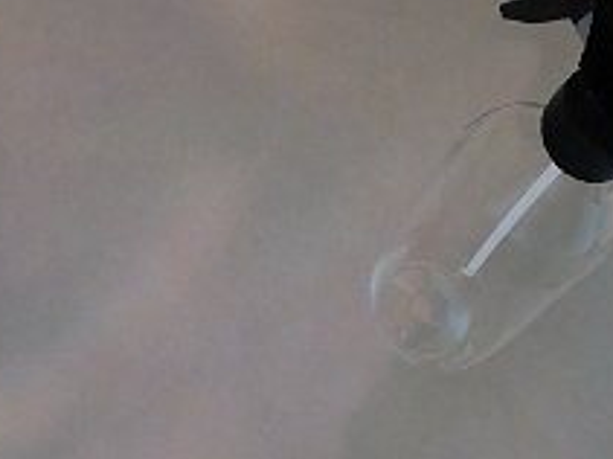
Question: Give the 3D distance separating the spot at pixel <216, 97> and the clear spray bottle seen at <498, 271>. Answer in centimetres.
Answer: 16.7 centimetres

Question: Give the 3D distance separating the spot at pixel <315, 45> and the spot at pixel <280, 129>. Answer in centimetres.
Answer: 4.7 centimetres

Question: Give the 3D distance separating the spot at pixel <21, 210> and the spot at pixel <111, 222>. Answer in centimetres.
Answer: 3.4 centimetres

Question: Give the 3D distance separating the spot at pixel <24, 451> and the spot at pixel <413, 126>. Answer in centimetres.
Answer: 21.7 centimetres

Question: The clear spray bottle seen at <498, 271> vs the spot at pixel <216, 97>, which is nearer the lens?
Answer: The clear spray bottle seen at <498, 271>

